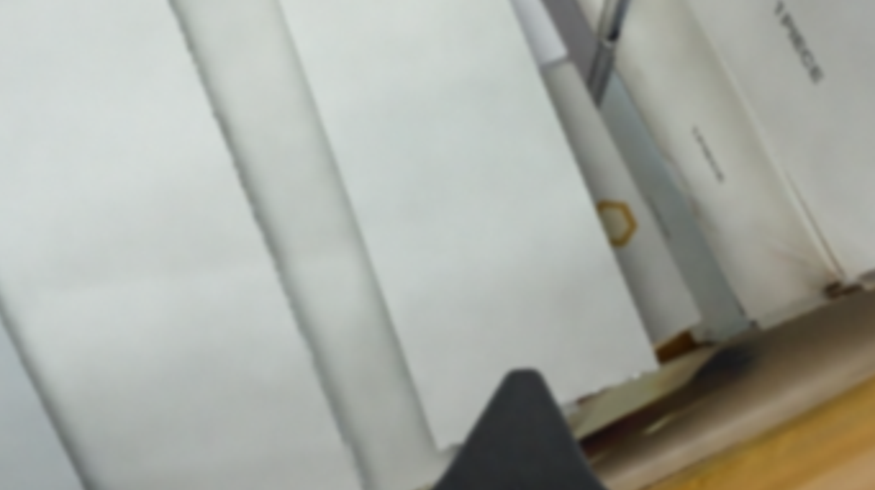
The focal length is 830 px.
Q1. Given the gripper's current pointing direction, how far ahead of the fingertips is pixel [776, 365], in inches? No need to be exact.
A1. About 6 inches.

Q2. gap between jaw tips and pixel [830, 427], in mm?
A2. About 98 millimeters.

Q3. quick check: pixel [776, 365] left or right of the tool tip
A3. Right.

